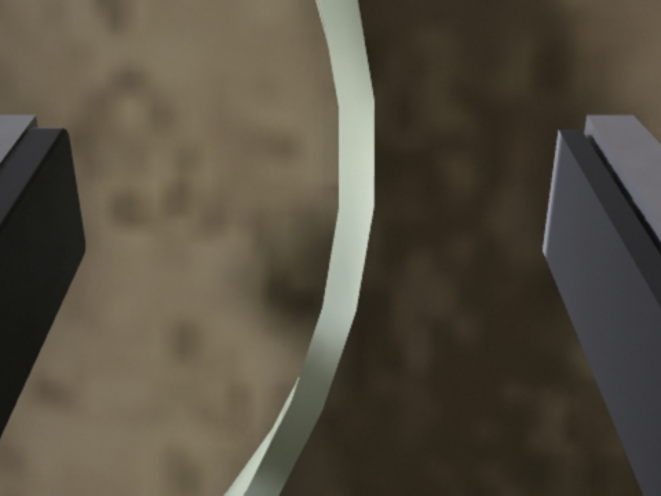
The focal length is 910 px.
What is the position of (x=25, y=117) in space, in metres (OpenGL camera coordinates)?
(-0.026, 0.011, -0.079)

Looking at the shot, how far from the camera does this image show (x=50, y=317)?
73mm

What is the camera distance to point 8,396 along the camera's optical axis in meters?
0.064

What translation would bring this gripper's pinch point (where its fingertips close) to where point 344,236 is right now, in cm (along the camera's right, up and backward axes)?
(0.3, -0.4, 0.4)

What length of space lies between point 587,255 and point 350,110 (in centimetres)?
2.3

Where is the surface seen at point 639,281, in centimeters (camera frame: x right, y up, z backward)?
(2.0, -0.2, -5.8)

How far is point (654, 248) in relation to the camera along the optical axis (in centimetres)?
6.0

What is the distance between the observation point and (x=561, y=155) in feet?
0.254

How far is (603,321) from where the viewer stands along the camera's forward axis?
0.065 metres

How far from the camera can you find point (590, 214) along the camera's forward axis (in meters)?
0.069

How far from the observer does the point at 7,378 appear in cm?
6.3

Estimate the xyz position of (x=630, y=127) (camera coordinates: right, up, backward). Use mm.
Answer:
(25, 10, -77)

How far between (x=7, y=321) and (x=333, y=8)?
0.035 m

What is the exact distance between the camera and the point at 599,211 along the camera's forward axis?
0.066 m

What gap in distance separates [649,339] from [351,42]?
0.035 m

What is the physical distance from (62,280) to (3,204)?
13 mm

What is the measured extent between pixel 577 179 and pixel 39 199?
42 millimetres

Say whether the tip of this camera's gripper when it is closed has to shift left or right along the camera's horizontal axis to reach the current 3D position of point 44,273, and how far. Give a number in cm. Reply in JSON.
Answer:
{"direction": "left", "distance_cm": 2.1}

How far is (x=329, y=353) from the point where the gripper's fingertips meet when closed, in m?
0.015

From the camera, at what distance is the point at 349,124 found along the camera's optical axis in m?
0.076
